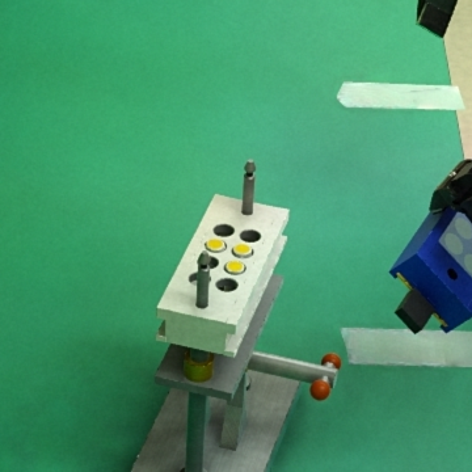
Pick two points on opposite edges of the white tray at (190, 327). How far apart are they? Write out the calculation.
True size ≈ 6.8 cm
Edges: (182, 257), (263, 293)
Apparent size = √((263 − 182)² + (293 − 257)²) = 89 px
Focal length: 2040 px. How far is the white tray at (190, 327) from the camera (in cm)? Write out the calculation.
Depth = focal length × true size ÷ apparent size = 2040 × 6.8 ÷ 89 = 155.9 cm
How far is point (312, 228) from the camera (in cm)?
189.3
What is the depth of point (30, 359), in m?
1.72
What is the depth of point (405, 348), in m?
1.77
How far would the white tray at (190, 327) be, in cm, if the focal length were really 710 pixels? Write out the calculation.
Depth = focal length × true size ÷ apparent size = 710 × 6.8 ÷ 89 = 54.2 cm
